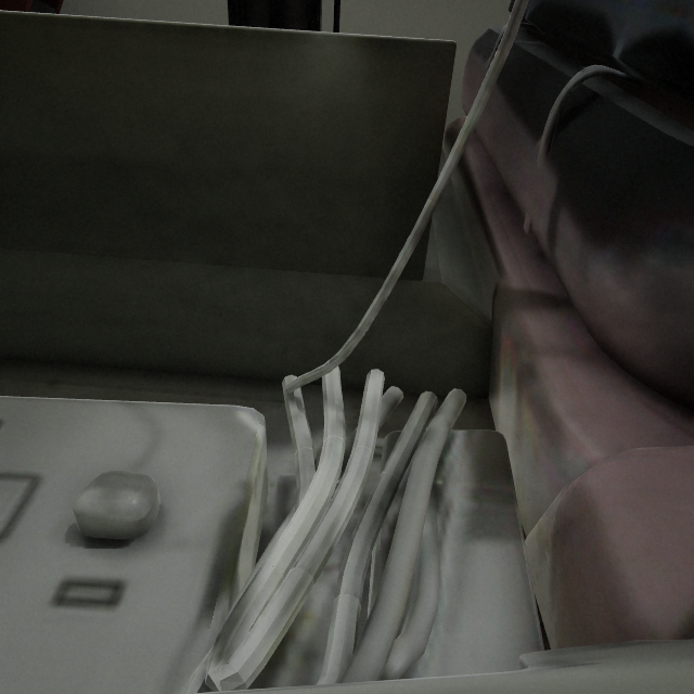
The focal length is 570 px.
For this photo, is the coiled white cable seen at x=255, y=638 or the small white knob seen at x=114, y=496 closer to the camera?
=> The coiled white cable
How much distance separates the camera from the surface at x=367, y=135?
=> Roughly 179 millimeters
Check whether the distance from the camera to the surface at x=26, y=313 exceeds 100 millimeters. Return a boolean.
=> True
Tell me the distance from the viewpoint to the surface at x=293, y=269.
=> Roughly 207 millimeters
Give me the depth of the surface at x=174, y=648.
=> Roughly 113 millimeters
How much distance lies between the coiled white cable seen at x=255, y=638 and the surface at x=293, y=269, point to point?
=> Roughly 132 millimeters
I need to know: is the surface at x=679, y=106 over 83 millimeters from the camera? Return a boolean.
=> True
Tell me the distance from the camera to the surface at x=189, y=530.
=> Roughly 137 millimeters
